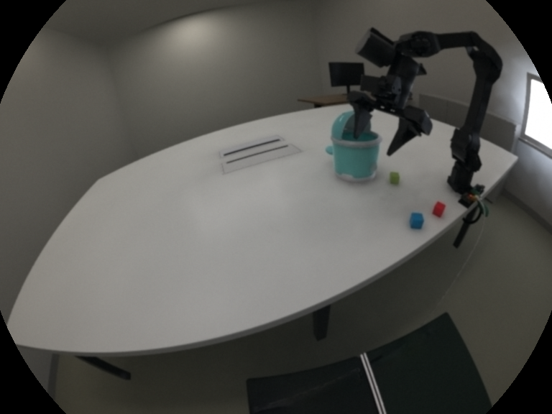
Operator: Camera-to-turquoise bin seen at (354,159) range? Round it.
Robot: Its depth is about 19 inches.
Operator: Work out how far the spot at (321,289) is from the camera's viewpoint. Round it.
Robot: Approximately 12 inches.
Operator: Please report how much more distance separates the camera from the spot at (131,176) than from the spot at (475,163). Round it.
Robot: About 27 inches.
